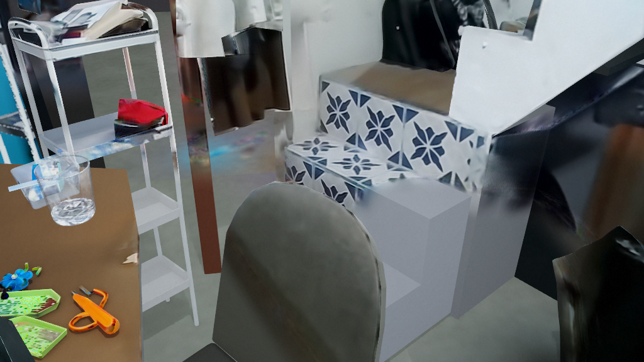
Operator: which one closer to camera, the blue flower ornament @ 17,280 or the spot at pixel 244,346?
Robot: the blue flower ornament @ 17,280
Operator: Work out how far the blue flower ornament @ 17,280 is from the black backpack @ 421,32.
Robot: roughly 1536 millimeters
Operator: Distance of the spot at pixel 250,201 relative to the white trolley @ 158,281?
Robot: roughly 728 millimeters
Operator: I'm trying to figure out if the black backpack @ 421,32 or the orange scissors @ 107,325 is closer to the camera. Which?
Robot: the orange scissors
